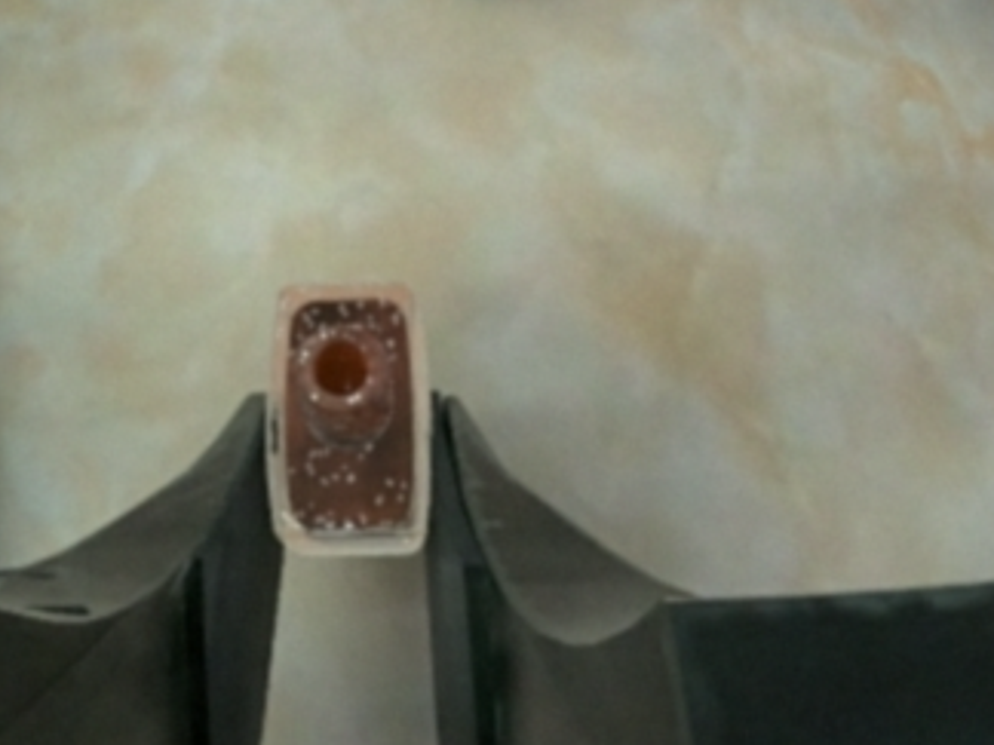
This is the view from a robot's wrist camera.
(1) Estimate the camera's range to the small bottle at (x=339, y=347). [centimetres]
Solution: The small bottle at (x=339, y=347) has a depth from the camera of 11.5 centimetres.
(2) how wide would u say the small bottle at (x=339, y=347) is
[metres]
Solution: The span of the small bottle at (x=339, y=347) from edge to edge is 0.021 metres.
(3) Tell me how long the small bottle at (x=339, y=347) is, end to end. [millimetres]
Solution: The longest measurement of the small bottle at (x=339, y=347) is around 37 millimetres.
